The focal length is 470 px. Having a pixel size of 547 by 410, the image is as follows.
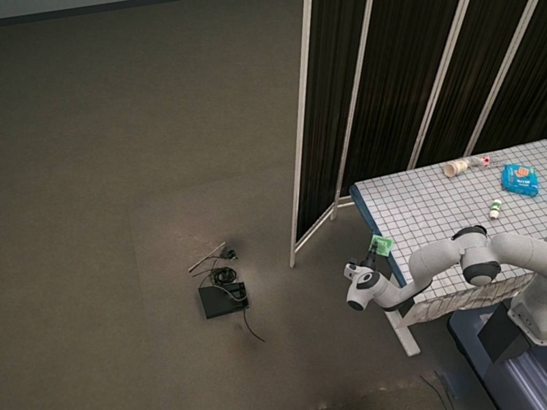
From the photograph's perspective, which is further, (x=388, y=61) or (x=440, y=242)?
(x=388, y=61)

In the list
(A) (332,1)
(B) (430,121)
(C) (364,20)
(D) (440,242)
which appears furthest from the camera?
(B) (430,121)

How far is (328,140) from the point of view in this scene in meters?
2.449

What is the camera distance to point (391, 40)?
2.245m

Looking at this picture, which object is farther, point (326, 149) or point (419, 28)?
point (326, 149)

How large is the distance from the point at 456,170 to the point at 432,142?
0.620m

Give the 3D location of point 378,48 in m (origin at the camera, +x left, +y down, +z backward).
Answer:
(-0.502, -0.749, -2.261)

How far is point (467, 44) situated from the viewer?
7.961ft

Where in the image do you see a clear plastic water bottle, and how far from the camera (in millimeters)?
(502,158), 2407 millimeters

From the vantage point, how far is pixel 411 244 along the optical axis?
212.2cm

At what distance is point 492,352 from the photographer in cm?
209.9

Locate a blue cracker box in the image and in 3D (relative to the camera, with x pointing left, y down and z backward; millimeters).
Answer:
(516, 174), at (-1201, -149, -2340)

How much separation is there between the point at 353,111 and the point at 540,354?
1449mm

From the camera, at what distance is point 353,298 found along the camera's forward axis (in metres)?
1.861

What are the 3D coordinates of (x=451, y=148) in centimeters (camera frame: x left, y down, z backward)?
(-116.6, -37.0, -310.6)

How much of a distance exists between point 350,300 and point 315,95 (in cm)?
89.1

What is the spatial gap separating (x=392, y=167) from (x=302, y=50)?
4.473 feet

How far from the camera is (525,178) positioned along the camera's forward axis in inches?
91.53

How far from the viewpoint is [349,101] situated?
2428 millimetres
